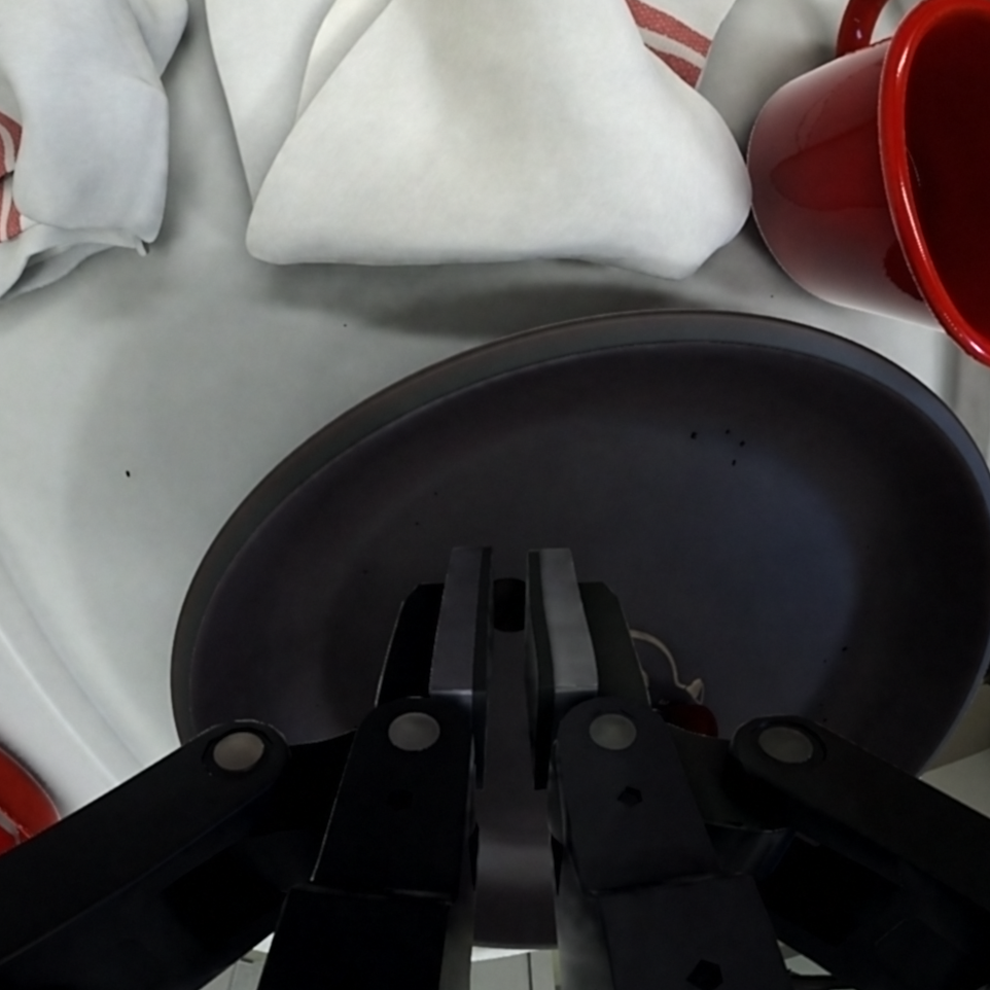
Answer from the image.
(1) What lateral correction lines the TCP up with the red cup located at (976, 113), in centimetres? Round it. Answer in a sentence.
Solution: The side-to-side move that centers the gripper on the red cup located at (976, 113) is 14 centimetres to the right.
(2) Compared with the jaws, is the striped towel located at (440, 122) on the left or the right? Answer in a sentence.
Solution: Aligning the TCP with the striped towel located at (440, 122) requires a shift to the left.
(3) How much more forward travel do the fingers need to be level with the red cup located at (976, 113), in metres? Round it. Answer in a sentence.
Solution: Along where the gripper points, the separation between its tips and the red cup located at (976, 113) is 0.05 metres.
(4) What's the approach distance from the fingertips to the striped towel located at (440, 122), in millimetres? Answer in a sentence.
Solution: The striped towel located at (440, 122) lies ahead of the gripper tips, along the gripper axis, by 49 millimetres.
